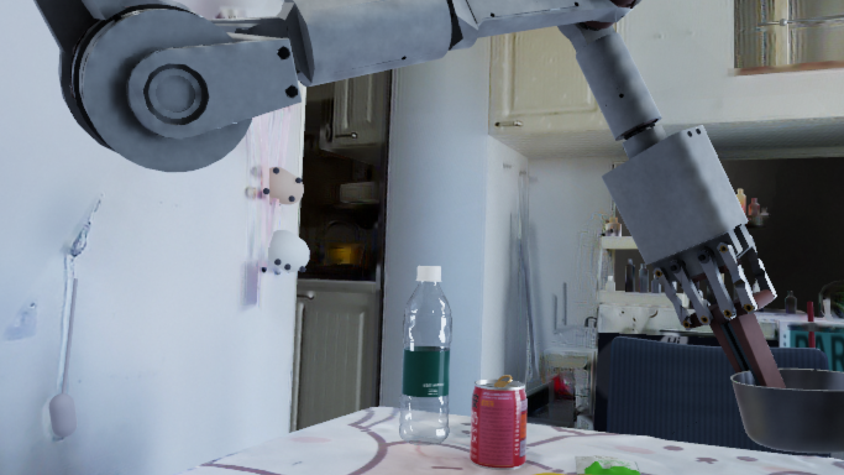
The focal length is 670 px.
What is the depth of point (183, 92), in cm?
27.1
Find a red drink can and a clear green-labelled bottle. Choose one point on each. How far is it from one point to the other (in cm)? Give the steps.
Red drink can: at (499, 423), depth: about 74.0 cm
Clear green-labelled bottle: at (430, 333), depth: about 83.3 cm
Difference in the image plane: about 11.6 cm
Depth difference = 83.3 - 74.0 = 9.3 cm
Straight-line distance = sqrt(difference in the image plane^2 + depth difference^2) = sqrt(11.6^2 + 9.3^2) = 14.9 cm
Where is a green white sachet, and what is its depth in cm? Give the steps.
Position in the image: (597, 465)
Opposite edges: (575, 463), (638, 468)
Span in pixels = sqrt((638 - 575)^2 + (468 - 463)^2) = 63 px
True span: about 6.9 cm
Distance = focal length * true span / span in pixels = 670 * 6.9 / 63 = 73.4 cm
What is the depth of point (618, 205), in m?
0.55
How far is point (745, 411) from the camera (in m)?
0.45
